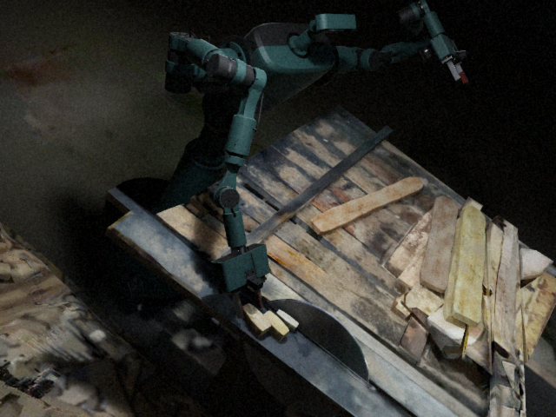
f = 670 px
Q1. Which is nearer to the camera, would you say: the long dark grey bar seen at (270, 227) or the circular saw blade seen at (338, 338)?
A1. the circular saw blade

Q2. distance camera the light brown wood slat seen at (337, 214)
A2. 2.08 metres

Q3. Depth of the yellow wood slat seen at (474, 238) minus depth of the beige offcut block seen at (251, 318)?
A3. 0.56 metres

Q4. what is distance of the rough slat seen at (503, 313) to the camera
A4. 1.97 metres

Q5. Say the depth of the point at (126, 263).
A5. 2.58 metres

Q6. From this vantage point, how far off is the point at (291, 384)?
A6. 1.79 metres

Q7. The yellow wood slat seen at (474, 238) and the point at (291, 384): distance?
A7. 0.81 metres

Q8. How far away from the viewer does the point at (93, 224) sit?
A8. 2.71 metres

